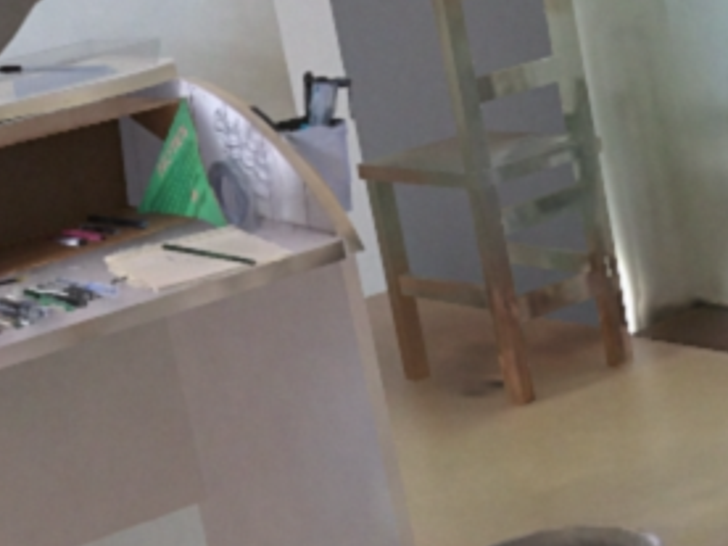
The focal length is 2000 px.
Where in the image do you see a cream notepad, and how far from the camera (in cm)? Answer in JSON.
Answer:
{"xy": [151, 262], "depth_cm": 192.4}

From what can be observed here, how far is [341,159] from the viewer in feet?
6.55

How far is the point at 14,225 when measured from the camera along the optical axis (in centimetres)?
218.7

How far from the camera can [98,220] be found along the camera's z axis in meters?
2.19

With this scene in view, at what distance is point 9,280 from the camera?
198.4 cm

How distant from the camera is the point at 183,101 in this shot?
2080mm

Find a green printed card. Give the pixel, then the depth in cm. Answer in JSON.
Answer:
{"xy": [170, 180], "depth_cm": 213.3}
